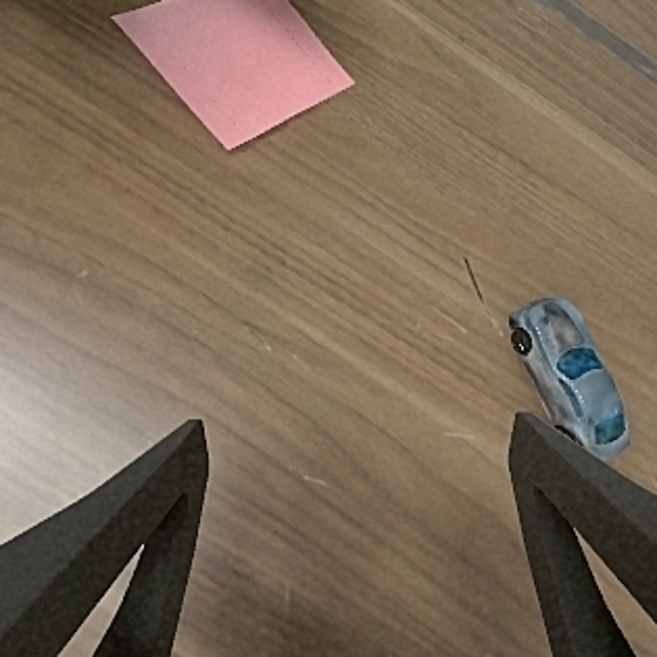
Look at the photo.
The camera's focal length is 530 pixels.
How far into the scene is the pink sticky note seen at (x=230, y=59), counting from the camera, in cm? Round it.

22 cm

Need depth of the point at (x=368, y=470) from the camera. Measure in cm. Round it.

20 cm

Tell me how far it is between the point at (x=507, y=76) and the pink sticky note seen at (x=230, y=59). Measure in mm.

146 mm

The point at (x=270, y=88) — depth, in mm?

225 mm

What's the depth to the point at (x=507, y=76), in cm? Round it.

27 cm

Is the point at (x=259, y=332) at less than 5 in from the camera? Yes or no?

no

